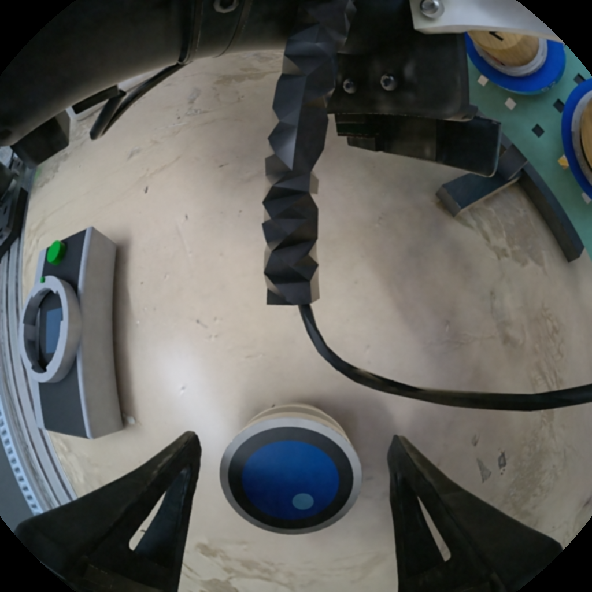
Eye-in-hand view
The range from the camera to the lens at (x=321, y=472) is 77 millimeters.
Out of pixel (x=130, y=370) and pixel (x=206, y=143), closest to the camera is pixel (x=130, y=370).
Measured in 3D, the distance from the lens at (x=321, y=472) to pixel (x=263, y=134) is 219 millimeters.
